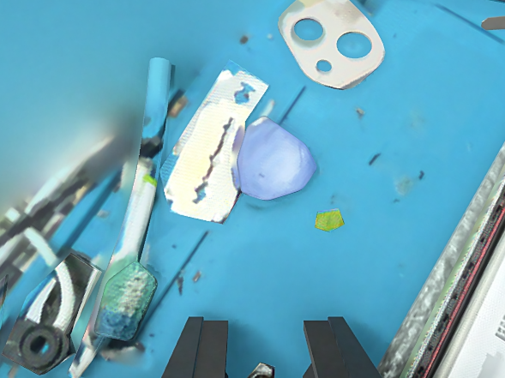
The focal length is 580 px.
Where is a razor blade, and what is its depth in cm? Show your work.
Location: (211, 137)
Edge pixels: (180, 215), (261, 79)
Size in pixels = √((261 − 180)² + (215 − 79)²) = 158 px
True size ≈ 5.7 cm
Depth = focal length × true size / size in pixels = 580 × 5.7 / 158 = 20.9 cm
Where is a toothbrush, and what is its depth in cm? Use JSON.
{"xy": [124, 273], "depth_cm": 18.3}
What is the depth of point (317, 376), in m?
0.141
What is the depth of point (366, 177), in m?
0.203
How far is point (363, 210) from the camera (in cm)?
20.0
